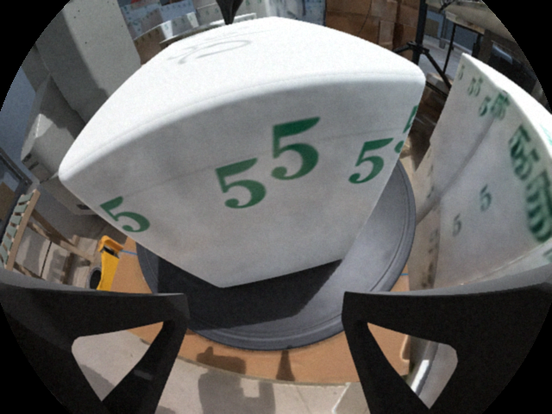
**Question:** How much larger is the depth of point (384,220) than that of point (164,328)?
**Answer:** 14.3 cm

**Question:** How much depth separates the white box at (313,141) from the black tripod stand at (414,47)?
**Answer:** 38.4 cm

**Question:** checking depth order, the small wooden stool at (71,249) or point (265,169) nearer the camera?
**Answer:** point (265,169)

